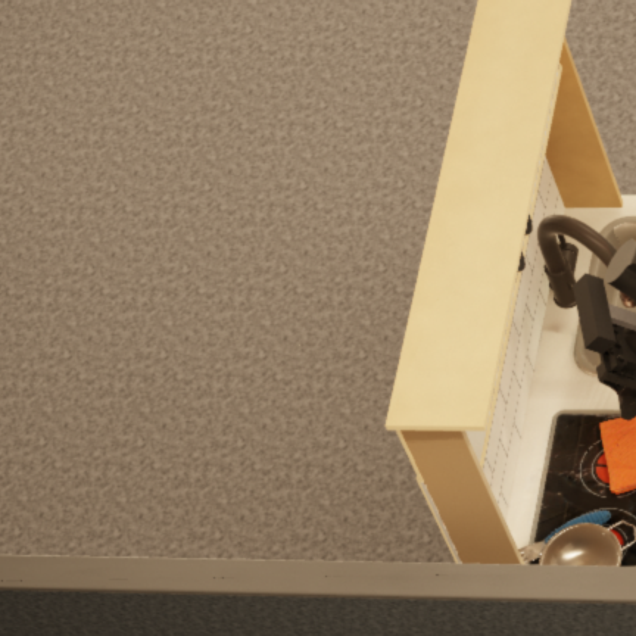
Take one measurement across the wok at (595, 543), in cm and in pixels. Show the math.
Actual size: about 10.6 cm
Edge pixels: (546, 543), (633, 543)
Size in pixels = 633 - 546 = 87 px
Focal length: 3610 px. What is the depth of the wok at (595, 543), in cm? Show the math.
Distance from the camera = focal length * actual size / size in pixels = 3610 * 10.6 / 87 = 439.8 cm
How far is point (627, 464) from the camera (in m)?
4.346
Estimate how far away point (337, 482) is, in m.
5.263
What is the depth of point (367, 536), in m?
5.193
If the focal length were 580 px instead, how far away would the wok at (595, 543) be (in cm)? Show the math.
Distance from the camera = focal length * actual size / size in pixels = 580 * 10.6 / 87 = 70.7 cm
